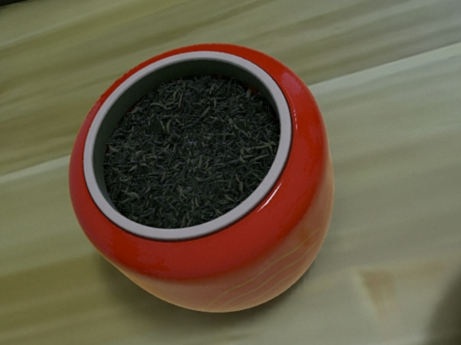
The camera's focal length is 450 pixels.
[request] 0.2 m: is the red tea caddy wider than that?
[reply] no
